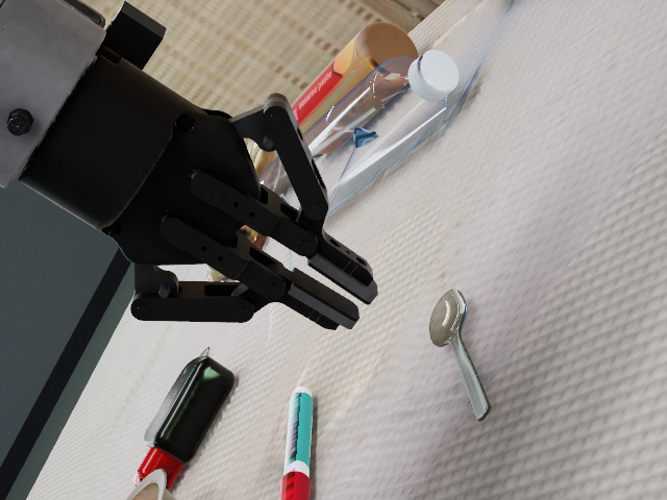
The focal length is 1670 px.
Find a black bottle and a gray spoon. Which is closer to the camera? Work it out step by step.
Black bottle: pixel (207, 398), depth ≈ 122.9 cm
Gray spoon: pixel (452, 320), depth ≈ 89.1 cm
Comparison: 89.1 < 122.9
Answer: gray spoon
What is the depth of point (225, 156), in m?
0.781
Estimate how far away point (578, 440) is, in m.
0.680
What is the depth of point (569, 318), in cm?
75.8
